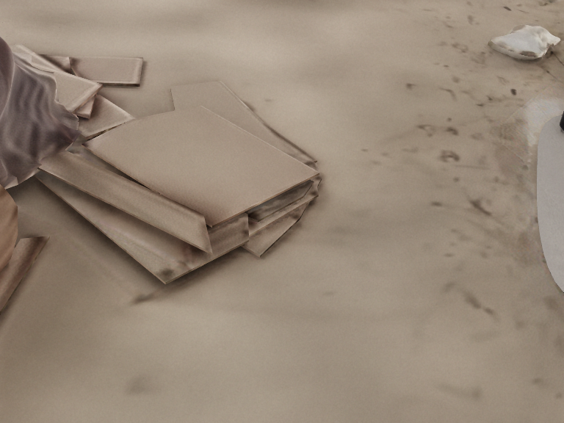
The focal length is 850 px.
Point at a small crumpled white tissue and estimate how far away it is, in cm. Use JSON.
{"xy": [537, 41], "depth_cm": 103.7}
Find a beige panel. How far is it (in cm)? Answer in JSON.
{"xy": [201, 158], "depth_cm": 79.9}
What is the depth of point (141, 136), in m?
0.824
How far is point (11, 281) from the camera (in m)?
0.678
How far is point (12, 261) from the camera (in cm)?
69.7
